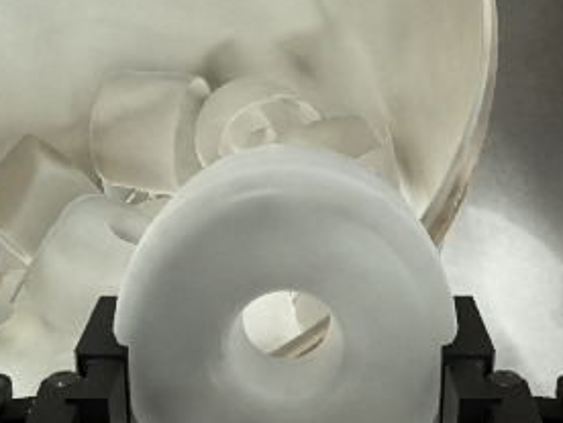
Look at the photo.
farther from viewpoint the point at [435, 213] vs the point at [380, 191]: the point at [435, 213]
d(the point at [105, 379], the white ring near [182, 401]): 0.014 m
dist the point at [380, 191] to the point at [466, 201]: 0.394 m
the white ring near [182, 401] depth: 0.165 m
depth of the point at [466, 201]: 0.563 m
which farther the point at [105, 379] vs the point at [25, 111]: the point at [25, 111]
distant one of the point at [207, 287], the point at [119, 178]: the point at [119, 178]
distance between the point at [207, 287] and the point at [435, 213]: 0.119 m
